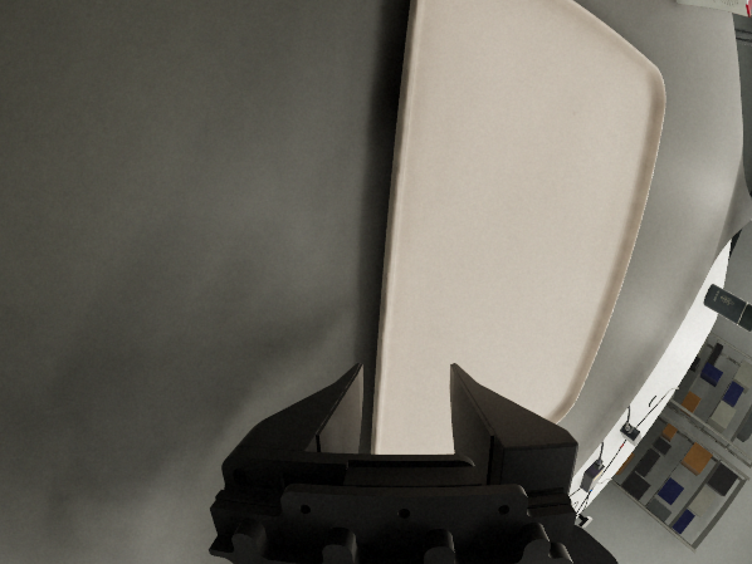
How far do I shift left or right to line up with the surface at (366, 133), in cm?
left 1.8cm

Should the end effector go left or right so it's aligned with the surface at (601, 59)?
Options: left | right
right

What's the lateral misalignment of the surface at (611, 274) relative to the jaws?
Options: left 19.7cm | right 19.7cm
right 19.7cm

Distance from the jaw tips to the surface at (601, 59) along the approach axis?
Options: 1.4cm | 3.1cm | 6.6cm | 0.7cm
6.6cm

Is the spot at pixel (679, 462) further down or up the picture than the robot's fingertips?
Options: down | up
down

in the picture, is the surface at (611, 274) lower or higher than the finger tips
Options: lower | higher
higher

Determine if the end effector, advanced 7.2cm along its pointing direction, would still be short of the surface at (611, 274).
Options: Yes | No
Yes

